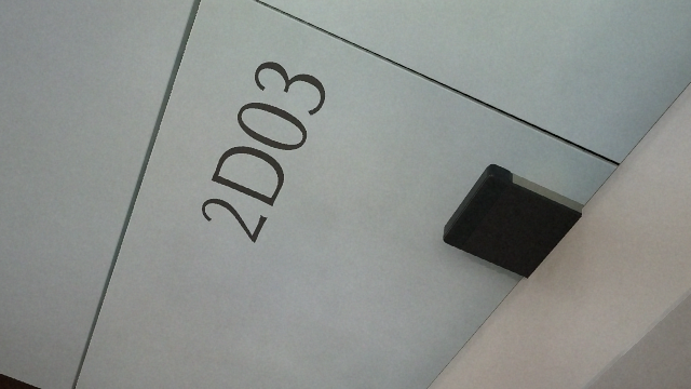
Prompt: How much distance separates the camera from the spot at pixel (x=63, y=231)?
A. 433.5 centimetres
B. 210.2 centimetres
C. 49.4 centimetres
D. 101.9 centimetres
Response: C

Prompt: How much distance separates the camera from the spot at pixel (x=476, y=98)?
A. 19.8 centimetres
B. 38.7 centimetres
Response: B

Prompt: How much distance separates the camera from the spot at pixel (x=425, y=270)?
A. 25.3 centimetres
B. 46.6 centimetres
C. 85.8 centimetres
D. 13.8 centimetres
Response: B

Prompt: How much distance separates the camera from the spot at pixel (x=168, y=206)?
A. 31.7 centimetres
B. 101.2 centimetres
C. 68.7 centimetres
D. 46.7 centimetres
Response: D

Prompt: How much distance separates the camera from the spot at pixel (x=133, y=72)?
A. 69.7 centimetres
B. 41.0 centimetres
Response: B

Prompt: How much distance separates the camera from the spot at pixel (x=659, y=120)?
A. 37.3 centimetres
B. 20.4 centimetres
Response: A

